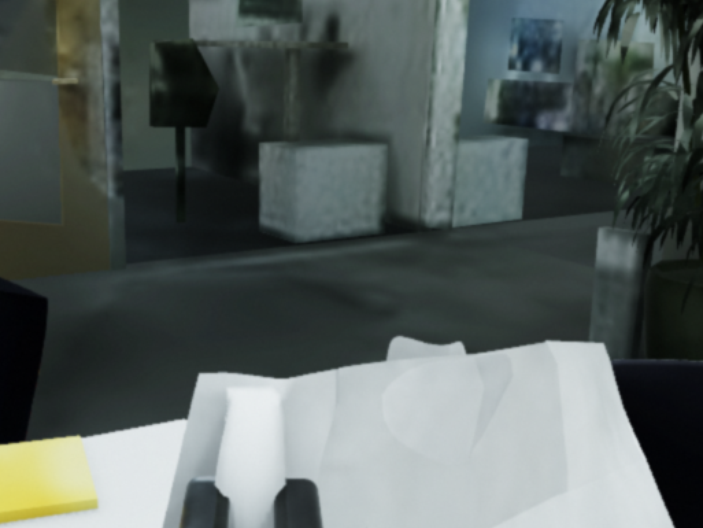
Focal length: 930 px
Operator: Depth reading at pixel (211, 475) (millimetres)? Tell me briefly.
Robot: Around 139 millimeters.
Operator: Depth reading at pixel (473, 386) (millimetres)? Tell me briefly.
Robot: Around 172 millimeters.
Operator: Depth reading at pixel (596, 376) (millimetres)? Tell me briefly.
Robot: Around 261 millimeters.
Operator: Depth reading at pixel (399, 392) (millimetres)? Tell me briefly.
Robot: Around 160 millimeters.
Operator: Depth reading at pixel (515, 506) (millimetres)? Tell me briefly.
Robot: Around 197 millimeters.
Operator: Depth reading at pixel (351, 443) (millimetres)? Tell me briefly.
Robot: Around 153 millimeters.
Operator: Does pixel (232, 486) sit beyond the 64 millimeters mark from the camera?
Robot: Yes.
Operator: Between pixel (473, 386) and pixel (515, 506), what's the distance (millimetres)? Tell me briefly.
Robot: Best guess: 39 millimeters.
